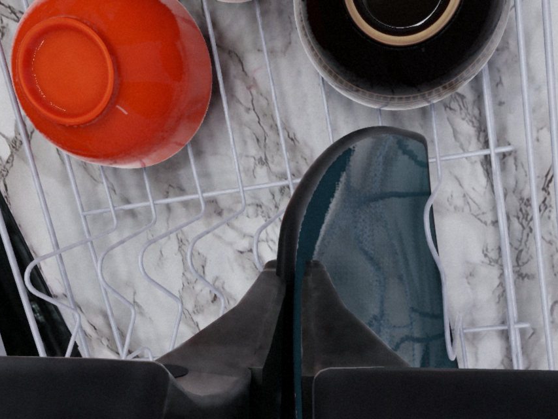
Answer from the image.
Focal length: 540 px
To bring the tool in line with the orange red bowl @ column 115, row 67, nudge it left.
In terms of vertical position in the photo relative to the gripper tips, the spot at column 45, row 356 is further down.
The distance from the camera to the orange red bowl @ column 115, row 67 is 26.7 centimeters.
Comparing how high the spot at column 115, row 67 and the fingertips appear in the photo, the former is higher.
